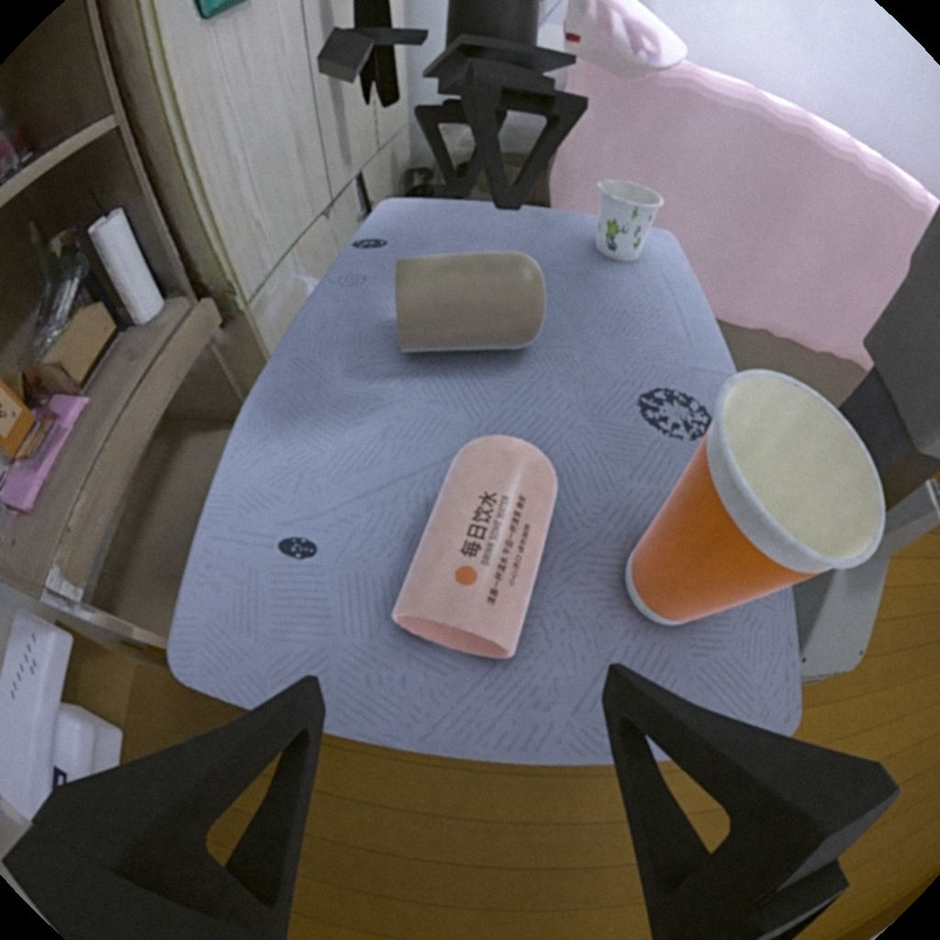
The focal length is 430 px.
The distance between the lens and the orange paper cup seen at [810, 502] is 15.7 centimetres.
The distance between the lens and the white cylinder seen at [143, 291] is 45.8 centimetres.
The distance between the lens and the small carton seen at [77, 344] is 39.4 centimetres.
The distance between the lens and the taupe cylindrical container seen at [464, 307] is 27.8 centimetres.
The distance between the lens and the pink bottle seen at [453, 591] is 17.3 centimetres.
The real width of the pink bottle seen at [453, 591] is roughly 5.7 centimetres.
